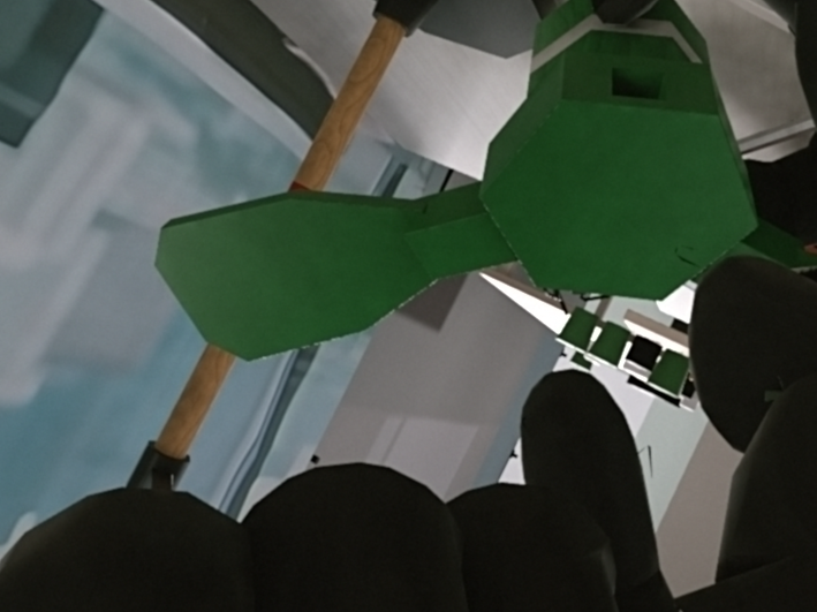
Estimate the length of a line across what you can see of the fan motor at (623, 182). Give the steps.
Real size ≈ 5.9 cm
Edges: (580, 292), (689, 19)
Apparent size = √((689 − 580)² + (292 − 19)²) = 294 px
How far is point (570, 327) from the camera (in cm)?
204.4
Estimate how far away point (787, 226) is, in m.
0.19
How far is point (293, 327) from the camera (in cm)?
17.8
